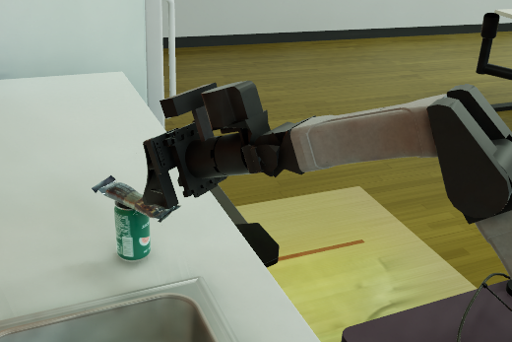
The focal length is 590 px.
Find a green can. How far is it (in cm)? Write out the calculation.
Location: (127, 236)
Endpoints: (115, 232), (149, 229)
Size in the image = sqrt((149 - 115)^2 + (232 - 229)^2) = 34 px
Actual size: about 5.5 cm
Distance from the camera = focal length * actual size / size in the image = 590 * 5.5 / 34 = 95.4 cm
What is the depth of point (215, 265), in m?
1.008
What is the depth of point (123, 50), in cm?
191.9
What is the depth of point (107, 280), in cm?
95.3
